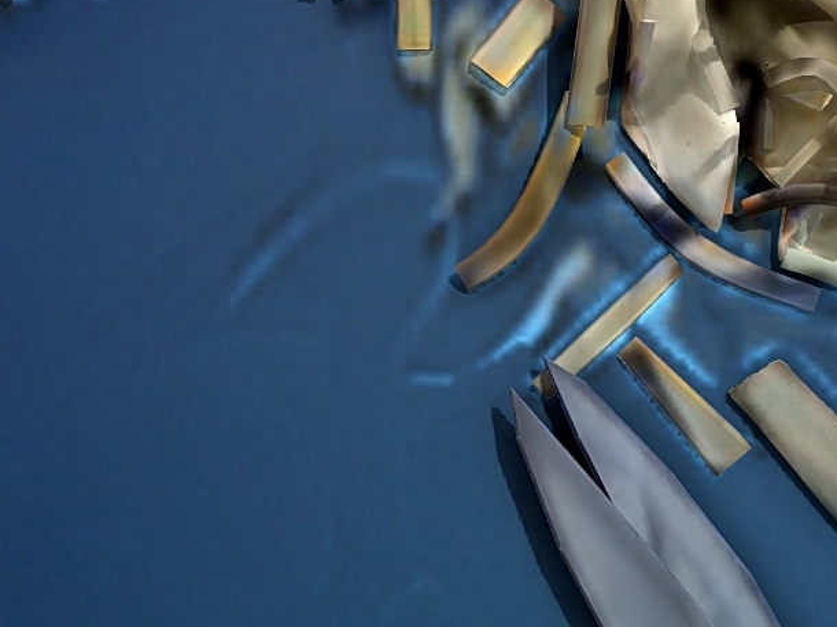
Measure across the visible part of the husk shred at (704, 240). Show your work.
Actual size ≈ 4.9 cm
Opposite edges: (609, 174), (805, 311)
Size in the image = √((805 − 609)² + (311 − 174)²) = 239 px
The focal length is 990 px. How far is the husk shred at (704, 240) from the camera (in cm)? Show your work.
Distance from the camera = focal length × actual size ÷ size in the image = 990 × 4.9 ÷ 239 = 20.3 cm
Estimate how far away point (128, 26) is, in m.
0.20
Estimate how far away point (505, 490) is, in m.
0.20
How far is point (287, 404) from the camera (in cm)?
20.0
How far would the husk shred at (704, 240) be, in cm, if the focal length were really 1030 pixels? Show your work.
Distance from the camera = focal length × actual size ÷ size in the image = 1030 × 4.9 ÷ 239 = 21.1 cm
